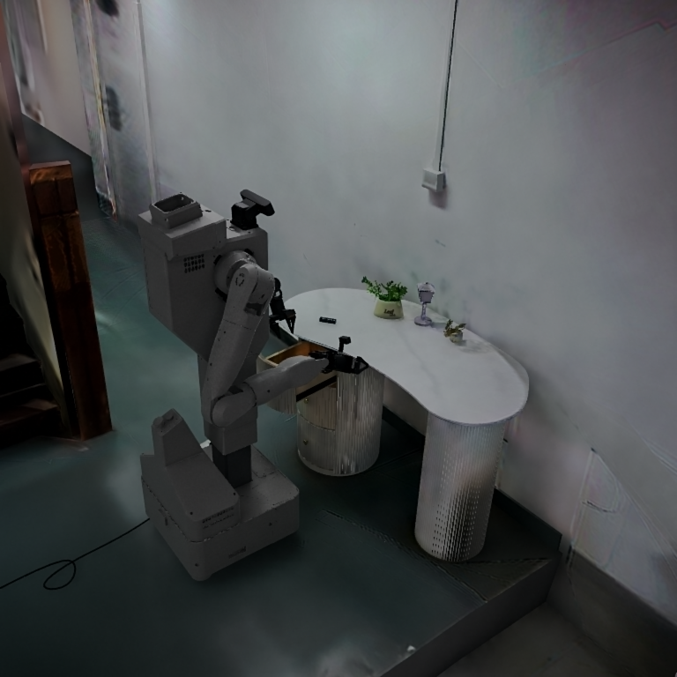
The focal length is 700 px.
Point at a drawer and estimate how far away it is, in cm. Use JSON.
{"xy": [312, 444], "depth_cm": 327.4}
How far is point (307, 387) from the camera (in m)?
2.95
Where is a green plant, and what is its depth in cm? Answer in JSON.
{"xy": [383, 308], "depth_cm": 307.1}
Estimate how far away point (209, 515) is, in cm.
257.7
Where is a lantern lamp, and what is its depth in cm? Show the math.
Location: (427, 289)
Edges: (423, 326), (426, 282)
Size in the image = √((426 - 423)² + (326 - 282)²) = 44 px
Actual size ≈ 19.8 cm
Depth = focal length · actual size / size in the image = 700 · 19.8 / 44 = 315.0 cm
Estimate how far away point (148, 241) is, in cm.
228.1
